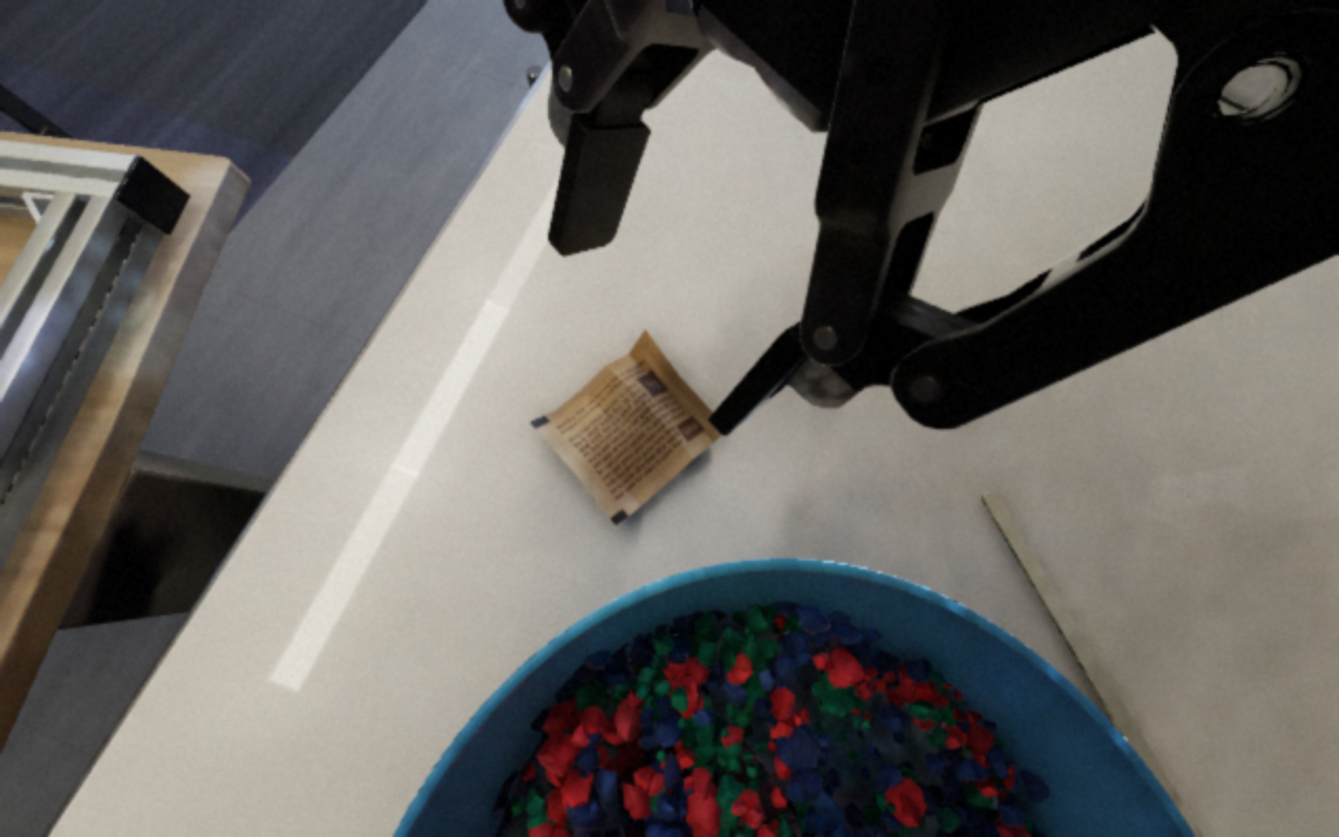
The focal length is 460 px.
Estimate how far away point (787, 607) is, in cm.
12.4
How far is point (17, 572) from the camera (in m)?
0.28
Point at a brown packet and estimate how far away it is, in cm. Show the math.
Location: (647, 404)
Edge pixels: (575, 473), (686, 383)
Apparent size = sqrt((686 - 575)**2 + (473 - 383)**2) = 143 px
True size ~ 5.5 cm
Depth = focal length * true size / apparent size = 460 * 5.5 / 143 = 17.7 cm
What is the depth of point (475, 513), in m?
0.17
